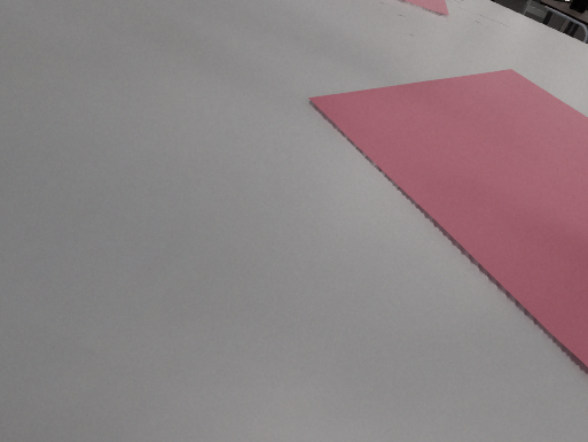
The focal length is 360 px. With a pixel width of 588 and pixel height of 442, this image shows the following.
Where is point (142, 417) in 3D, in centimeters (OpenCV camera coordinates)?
(-2.7, 4.0, 9.5)

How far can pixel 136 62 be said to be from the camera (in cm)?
18.9

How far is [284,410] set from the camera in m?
0.095

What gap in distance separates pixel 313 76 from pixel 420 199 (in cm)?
10.3

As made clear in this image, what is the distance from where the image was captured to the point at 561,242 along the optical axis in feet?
0.437

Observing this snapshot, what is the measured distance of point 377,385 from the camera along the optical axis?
98 millimetres

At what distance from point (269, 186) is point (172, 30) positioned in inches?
4.96

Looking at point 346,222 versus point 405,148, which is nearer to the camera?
point 346,222

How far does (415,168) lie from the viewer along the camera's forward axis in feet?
0.518

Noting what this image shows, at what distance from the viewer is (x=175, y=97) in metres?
0.174

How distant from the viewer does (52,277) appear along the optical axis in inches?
4.57

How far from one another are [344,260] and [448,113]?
0.130m

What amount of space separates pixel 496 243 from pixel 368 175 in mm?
61

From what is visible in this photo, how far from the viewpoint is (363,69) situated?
221 millimetres

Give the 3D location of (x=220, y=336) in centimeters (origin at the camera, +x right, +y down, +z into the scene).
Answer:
(-1.4, 2.8, 10.6)

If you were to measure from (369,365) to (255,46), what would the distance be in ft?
0.613

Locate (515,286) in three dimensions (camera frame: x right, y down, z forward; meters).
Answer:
(0.082, 0.024, 0.118)

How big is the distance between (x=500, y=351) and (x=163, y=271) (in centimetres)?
10.1

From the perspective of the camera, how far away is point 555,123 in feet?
0.686
